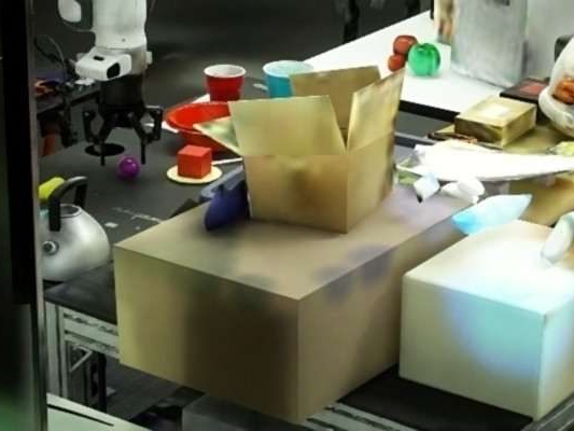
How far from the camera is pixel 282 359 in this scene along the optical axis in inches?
88.55

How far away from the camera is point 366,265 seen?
2.32 meters

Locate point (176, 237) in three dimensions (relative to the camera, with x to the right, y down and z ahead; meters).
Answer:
(-0.143, 0.028, 2.392)

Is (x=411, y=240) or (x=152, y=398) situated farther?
(x=152, y=398)

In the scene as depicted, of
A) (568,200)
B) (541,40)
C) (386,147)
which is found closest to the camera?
(386,147)

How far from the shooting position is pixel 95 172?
3.30m

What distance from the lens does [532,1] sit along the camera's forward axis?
3968mm

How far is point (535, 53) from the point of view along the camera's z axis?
4.03 m

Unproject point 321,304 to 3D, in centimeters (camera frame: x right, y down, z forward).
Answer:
(4.2, 10.8, 225.3)

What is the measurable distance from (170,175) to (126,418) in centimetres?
90.4

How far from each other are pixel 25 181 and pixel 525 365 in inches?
25.57

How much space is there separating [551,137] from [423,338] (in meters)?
1.18

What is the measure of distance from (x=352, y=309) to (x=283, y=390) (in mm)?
138

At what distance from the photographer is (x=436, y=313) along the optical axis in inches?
91.44

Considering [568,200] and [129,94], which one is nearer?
[568,200]

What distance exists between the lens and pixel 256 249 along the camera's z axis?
2.35 m

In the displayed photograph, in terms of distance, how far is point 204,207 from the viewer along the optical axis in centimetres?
249.0
